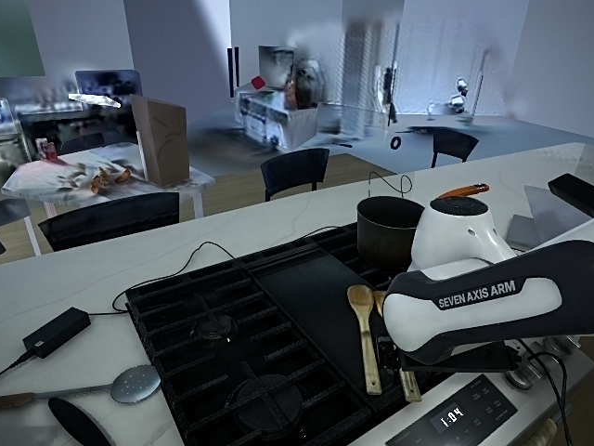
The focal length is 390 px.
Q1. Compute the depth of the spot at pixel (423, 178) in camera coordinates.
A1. about 1693 millimetres

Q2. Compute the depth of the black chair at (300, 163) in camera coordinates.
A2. about 1649 millimetres

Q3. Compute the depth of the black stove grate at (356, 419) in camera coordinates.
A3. about 613 millimetres

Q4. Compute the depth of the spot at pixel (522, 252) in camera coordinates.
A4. about 1146 millimetres

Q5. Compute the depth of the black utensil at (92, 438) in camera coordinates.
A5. about 592 millimetres

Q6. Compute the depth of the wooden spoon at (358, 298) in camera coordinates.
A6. about 881 millimetres

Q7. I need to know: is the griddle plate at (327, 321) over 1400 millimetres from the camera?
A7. no

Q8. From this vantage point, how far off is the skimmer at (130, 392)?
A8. about 689 millimetres

